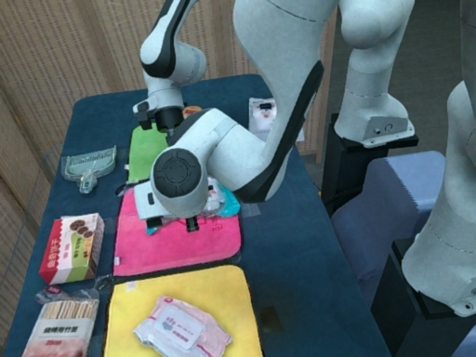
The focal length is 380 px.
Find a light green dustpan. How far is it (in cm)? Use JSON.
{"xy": [85, 174], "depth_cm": 102.8}
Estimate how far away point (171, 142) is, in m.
0.587
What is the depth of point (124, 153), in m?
1.135
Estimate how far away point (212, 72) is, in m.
1.719
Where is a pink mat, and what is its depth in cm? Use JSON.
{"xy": [209, 252], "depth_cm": 84.2}
